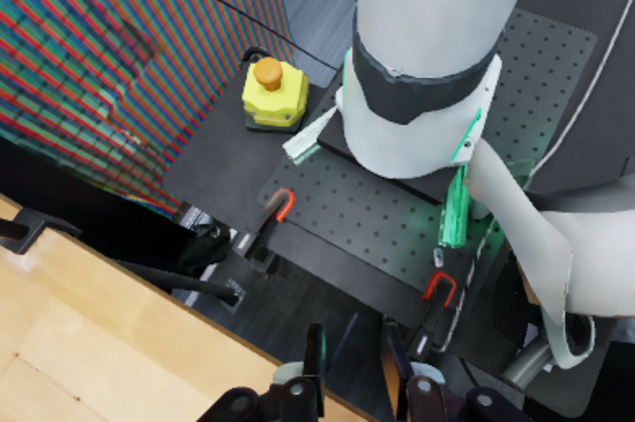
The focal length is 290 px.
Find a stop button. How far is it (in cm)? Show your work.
Location: (281, 90)
Opposite edges: (243, 93), (308, 97)
Apparent span = sqrt((308 - 243)**2 + (97 - 93)**2) = 65 px
Real span ~ 8.8 cm
Distance = focal length * real span / apparent span = 290 * 8.8 / 65 = 39.3 cm
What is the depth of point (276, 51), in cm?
124.3
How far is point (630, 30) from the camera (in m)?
0.44
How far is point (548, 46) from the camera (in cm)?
42.5
